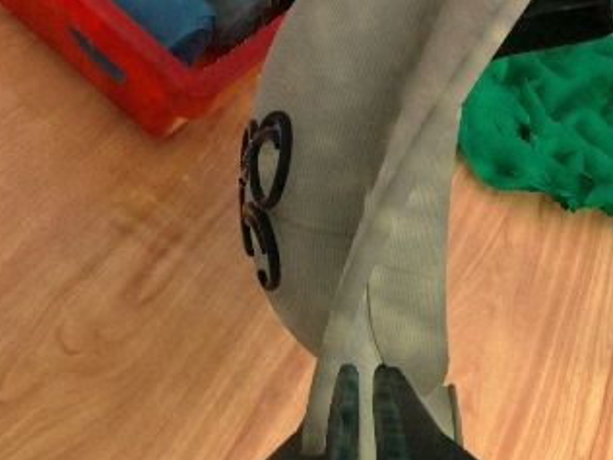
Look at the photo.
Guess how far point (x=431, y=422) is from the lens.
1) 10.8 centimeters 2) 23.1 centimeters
1
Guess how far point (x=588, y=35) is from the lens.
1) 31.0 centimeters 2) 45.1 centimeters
1
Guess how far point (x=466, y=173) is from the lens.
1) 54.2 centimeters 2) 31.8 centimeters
1
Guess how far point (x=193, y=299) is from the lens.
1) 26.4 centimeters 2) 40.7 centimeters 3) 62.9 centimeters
2
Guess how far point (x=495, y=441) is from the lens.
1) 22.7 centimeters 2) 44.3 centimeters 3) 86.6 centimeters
2
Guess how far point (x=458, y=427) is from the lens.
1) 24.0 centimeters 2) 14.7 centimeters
1
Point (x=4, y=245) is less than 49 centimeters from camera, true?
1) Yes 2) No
1
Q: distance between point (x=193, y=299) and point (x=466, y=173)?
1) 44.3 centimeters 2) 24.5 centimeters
2
